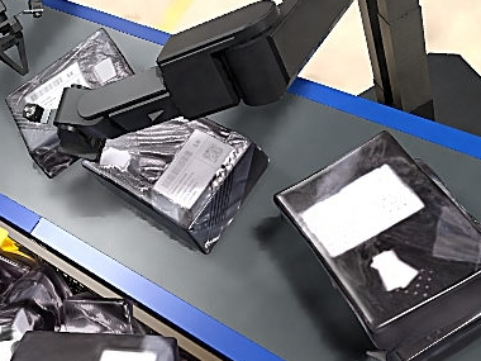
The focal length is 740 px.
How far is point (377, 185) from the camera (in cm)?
115.9
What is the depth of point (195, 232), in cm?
141.4
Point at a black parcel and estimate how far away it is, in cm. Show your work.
Pixel: (408, 221)
Endpoints: (358, 145), (463, 316)
Span in pixels = sqrt((463 - 358)^2 + (316 - 145)^2) = 201 px
Real span ≈ 30.9 cm
Depth = focal length * real span / span in pixels = 740 * 30.9 / 201 = 113.8 cm
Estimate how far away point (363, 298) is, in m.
1.085
